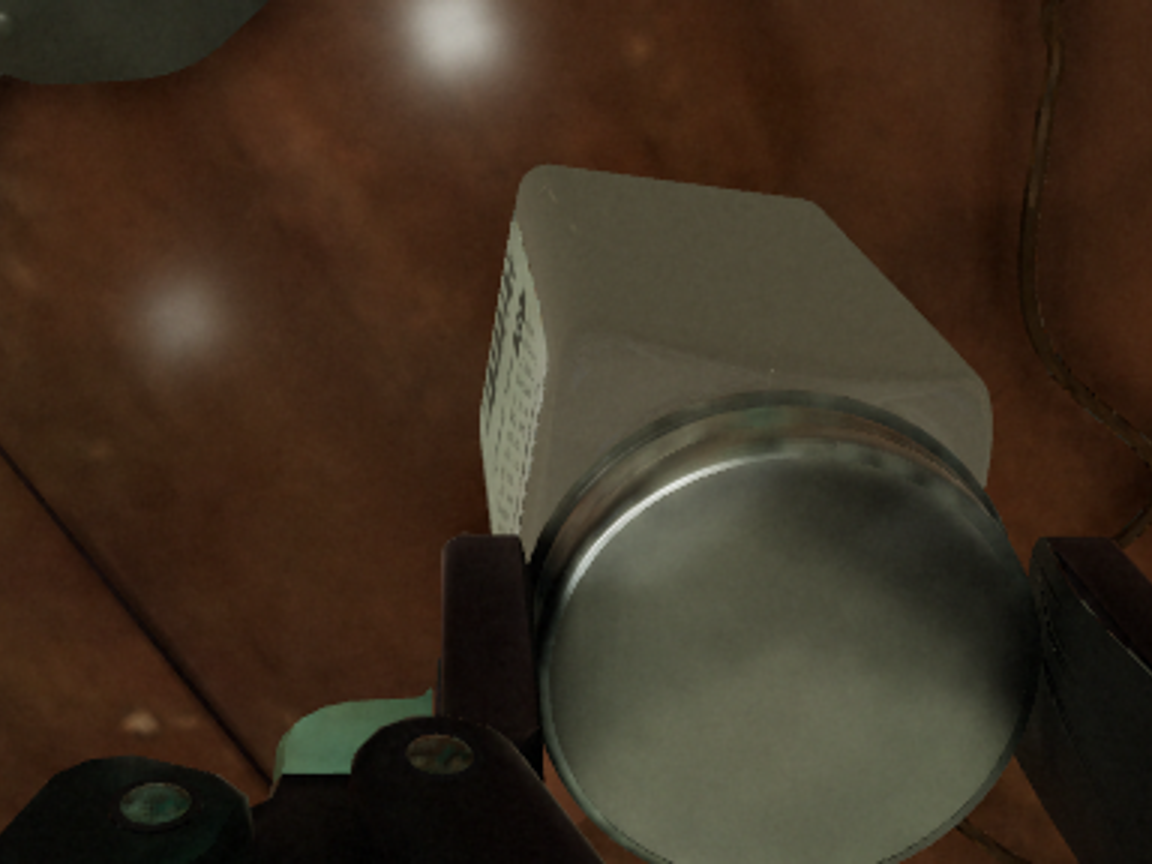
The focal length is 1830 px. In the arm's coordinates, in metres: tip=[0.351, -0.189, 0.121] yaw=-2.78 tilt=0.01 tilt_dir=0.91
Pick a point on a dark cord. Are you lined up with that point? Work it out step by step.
Dark cord: pixel (1030, 208)
Where the gripper would land: (652, 322)
Error right in the image ≈ 0.051 m
Error up in the image ≈ 0.016 m
Image right, in the arm's axes = (cos(yaw), sin(yaw)) = (cos(-2.78), sin(-2.78)) = (-0.935, -0.354)
Image up, in the arm's axes = (-sin(yaw), cos(yaw)) = (0.354, -0.935)
Move = error right * image right + error up * image up = 0.051 * (-0.935, -0.354) + 0.016 * (0.354, -0.935) = (-0.042, -0.033) m
Goal = tip + move = (0.351, -0.189) + (-0.042, -0.033) = (0.309, -0.222) m
Distance to move = sqrt((-0.042)^2 + (-0.033)^2) = 0.053 m
Lined up (within 0.02 m)? 0.053 >= 0.02, so no
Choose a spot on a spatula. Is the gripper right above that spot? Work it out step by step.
Spatula: pixel (46, 34)
Where the gripper would land: (652, 322)
Error right in the image ≈ -0.084 m
Error up in the image ≈ 0.038 m
Image right, in the arm's axes = (cos(yaw), sin(yaw)) = (cos(-2.78), sin(-2.78)) = (-0.935, -0.354)
Image up, in the arm's axes = (-sin(yaw), cos(yaw)) = (0.354, -0.935)
Move = error right * image right + error up * image up = -0.084 * (-0.935, -0.354) + 0.038 * (0.354, -0.935) = (0.092, -0.006) m
Goal = tip + move = (0.351, -0.189) + (0.092, -0.006) = (0.443, -0.195) m
Distance to move = sqrt(0.092^2 + (-0.006)^2) = 0.092 m
Lined up (within 0.02 m)? 0.092 >= 0.02, so no
